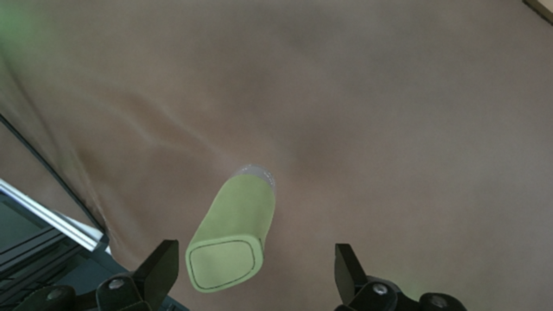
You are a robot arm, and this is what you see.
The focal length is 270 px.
### Need to know the nearer one: pixel (77,255) or pixel (386,124).
pixel (386,124)

### Is pixel (223,295) less than 800 mm from the camera? (yes/no)
yes

### What is the depth value of the green bottle at (262,172)?
approx. 374 mm

### Which sits closer to the camera, pixel (305,22) or pixel (102,250), in this frame?
pixel (305,22)

### please estimate depth for pixel (527,11)
approx. 389 mm

### At what distance from the camera does pixel (519,218) appear?
approx. 429 mm

